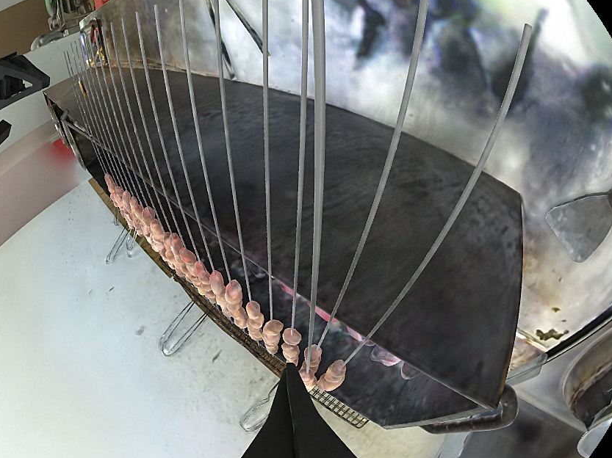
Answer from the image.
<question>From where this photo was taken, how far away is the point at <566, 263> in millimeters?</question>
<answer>approx. 237 mm</answer>
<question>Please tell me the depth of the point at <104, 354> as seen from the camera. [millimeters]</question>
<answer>approx. 531 mm</answer>
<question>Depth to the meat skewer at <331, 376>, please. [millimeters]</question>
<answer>approx. 196 mm</answer>
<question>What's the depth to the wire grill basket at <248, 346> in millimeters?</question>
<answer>approx. 528 mm</answer>
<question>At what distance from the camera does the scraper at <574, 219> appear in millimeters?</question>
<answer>approx. 204 mm</answer>
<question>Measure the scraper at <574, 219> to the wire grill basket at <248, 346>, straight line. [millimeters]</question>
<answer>approx. 614 mm</answer>
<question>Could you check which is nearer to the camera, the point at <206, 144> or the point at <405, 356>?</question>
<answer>the point at <405, 356></answer>
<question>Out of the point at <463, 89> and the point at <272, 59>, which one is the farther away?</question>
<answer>the point at <272, 59></answer>
